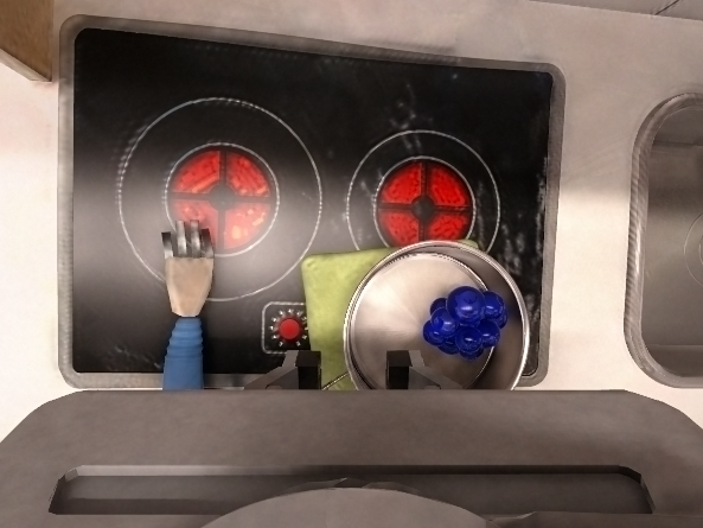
I'd like the distance from the camera to the fork at [190, 278]. Roughly is fine. Tell me briefly. Maybe 0.25 metres.
Is the camera more than 0.2 metres away from the spot at [31, 127]? yep
How far off is the spot at [363, 223] from whoever took this picture? Roughly is fine. Tell me briefly. Roughly 0.27 metres.
Estimate how far from the lens the spot at [567, 126] is. Roughly is fine. Tell me briefly. About 0.29 metres from the camera.
I need to know: is the spot at [38, 243] nearer the camera than the spot at [486, 474] is? nope
